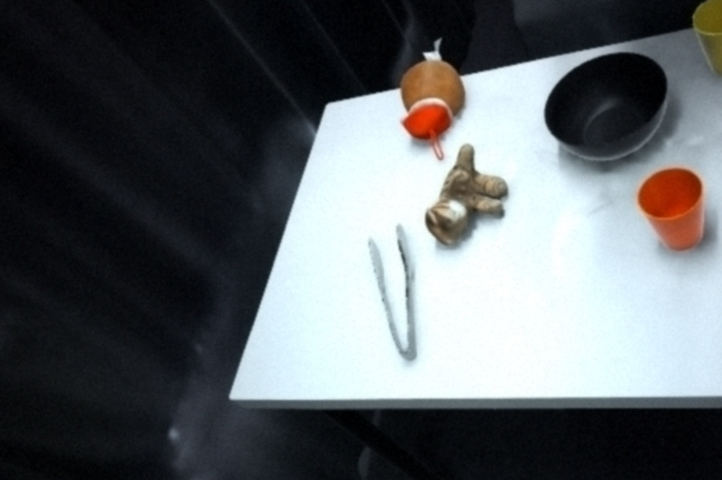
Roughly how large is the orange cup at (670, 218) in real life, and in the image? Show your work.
Physical size ≈ 10.1 cm
Opposite edges: (670, 168), (670, 249)
Size in the image = 249 − 168 = 81 px
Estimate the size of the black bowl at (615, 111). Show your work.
Physical size ≈ 17.6 cm
Opposite edges: (565, 148), (653, 60)
Size in the image = √((653 − 565)² + (148 − 60)²) = 124 px
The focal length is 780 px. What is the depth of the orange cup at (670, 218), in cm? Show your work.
Distance from the camera = focal length × physical size / size in the image = 780 × 10.1 / 81 = 97.3 cm
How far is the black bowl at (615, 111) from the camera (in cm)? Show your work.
Distance from the camera = focal length × physical size / size in the image = 780 × 17.6 / 124 = 110.7 cm
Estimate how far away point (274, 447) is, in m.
1.596
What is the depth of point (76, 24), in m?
1.194
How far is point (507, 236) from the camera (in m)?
1.114
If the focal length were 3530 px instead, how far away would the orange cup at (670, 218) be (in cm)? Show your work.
Distance from the camera = focal length × physical size / size in the image = 3530 × 10.1 / 81 = 440.2 cm
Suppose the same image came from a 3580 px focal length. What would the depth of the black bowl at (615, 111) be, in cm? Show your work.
Distance from the camera = focal length × physical size / size in the image = 3580 × 17.6 / 124 = 508.1 cm
